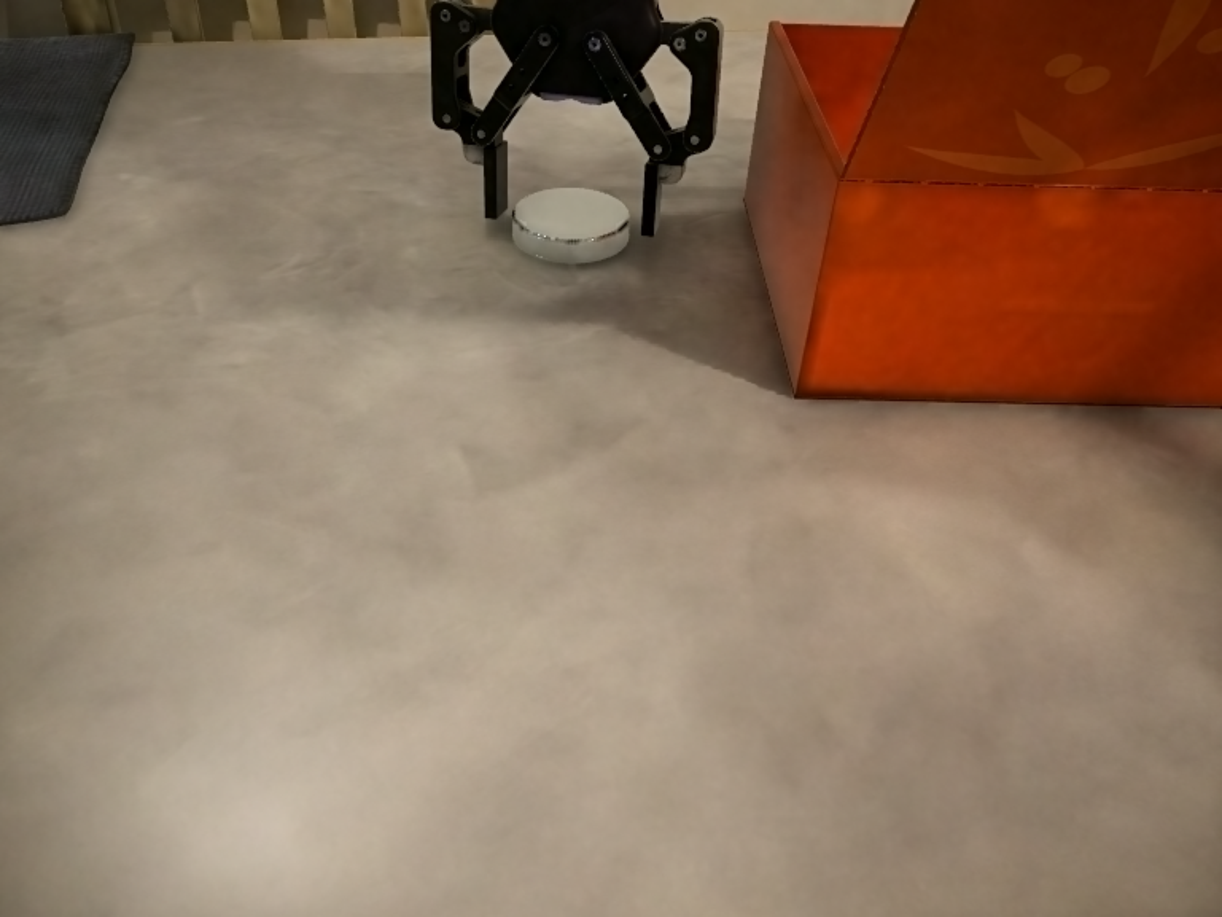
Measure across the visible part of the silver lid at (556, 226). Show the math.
Actual size ≈ 6.1 cm
Endpoints: (512, 226), (628, 226)
Apparent size = 628 - 512 = 116 px
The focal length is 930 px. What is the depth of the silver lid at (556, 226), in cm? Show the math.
Depth = focal length * actual size / apparent size = 930 * 6.1 / 116 = 48.9 cm
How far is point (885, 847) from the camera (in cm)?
25.1
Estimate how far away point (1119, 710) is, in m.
0.287
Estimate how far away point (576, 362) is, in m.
0.418
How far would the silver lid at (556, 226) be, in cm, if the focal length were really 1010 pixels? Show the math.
Depth = focal length * actual size / apparent size = 1010 * 6.1 / 116 = 53.1 cm
